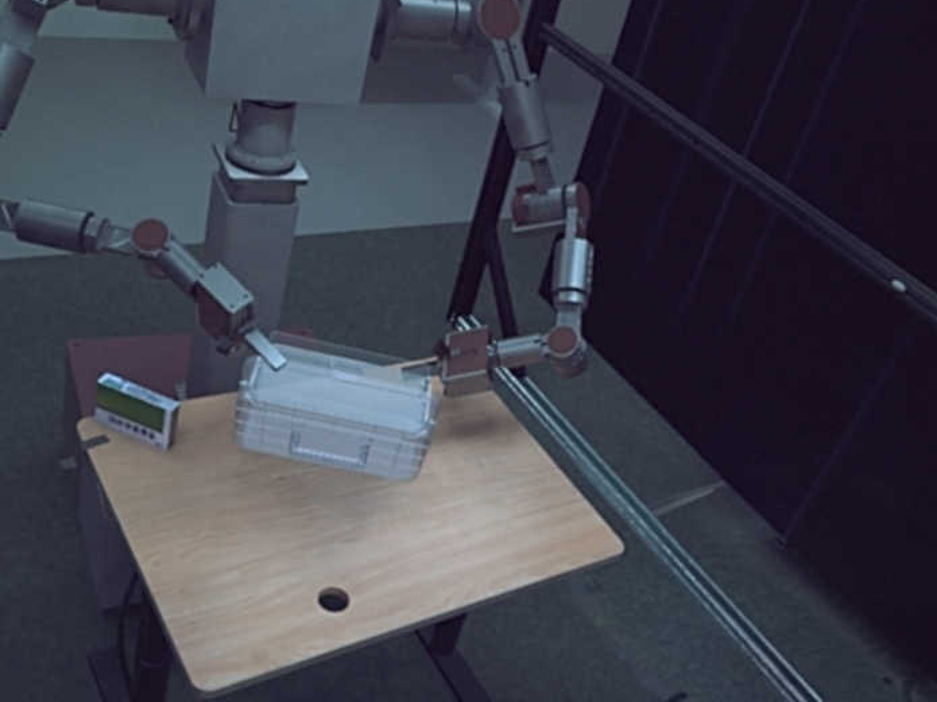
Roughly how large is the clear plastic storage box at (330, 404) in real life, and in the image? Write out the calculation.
Real size ≈ 30.6 cm
Edges: (240, 386), (435, 425)
Apparent size = √((435 - 240)² + (425 - 386)²) = 199 px
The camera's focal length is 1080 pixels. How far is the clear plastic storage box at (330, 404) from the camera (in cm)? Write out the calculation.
Distance = focal length · real size / apparent size = 1080 · 30.6 / 199 = 166.1 cm
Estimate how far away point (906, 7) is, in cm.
254.6
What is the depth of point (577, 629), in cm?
256.0
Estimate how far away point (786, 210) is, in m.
2.37
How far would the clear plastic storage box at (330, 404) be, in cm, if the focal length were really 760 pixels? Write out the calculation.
Distance = focal length · real size / apparent size = 760 · 30.6 / 199 = 116.9 cm
